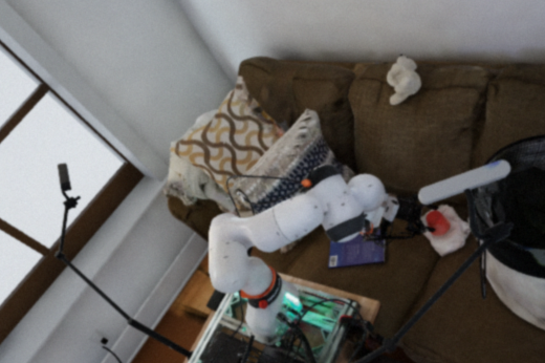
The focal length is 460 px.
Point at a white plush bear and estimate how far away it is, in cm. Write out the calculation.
Pixel: (408, 84)
Edge pixels: (386, 81), (420, 76)
Apparent span = √((420 - 386)² + (81 - 76)²) = 34 px
Physical span ≈ 12.2 cm
Distance = focal length · physical span / apparent span = 460 · 12.2 / 34 = 165.1 cm
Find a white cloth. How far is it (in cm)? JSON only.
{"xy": [456, 230], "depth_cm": 167.7}
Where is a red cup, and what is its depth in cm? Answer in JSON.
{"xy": [435, 222], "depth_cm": 165.9}
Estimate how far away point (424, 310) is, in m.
0.97
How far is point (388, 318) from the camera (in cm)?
165.8
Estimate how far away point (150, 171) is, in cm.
257.8
